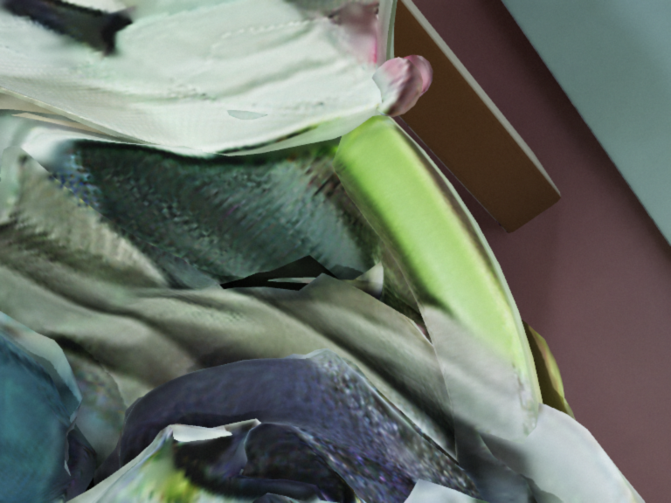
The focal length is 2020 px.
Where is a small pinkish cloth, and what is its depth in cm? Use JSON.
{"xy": [401, 84], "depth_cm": 78.6}
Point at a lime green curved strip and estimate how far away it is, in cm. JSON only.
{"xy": [382, 192], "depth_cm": 77.9}
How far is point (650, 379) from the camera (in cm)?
129.1
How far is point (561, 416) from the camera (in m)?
0.733
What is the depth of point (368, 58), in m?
0.795
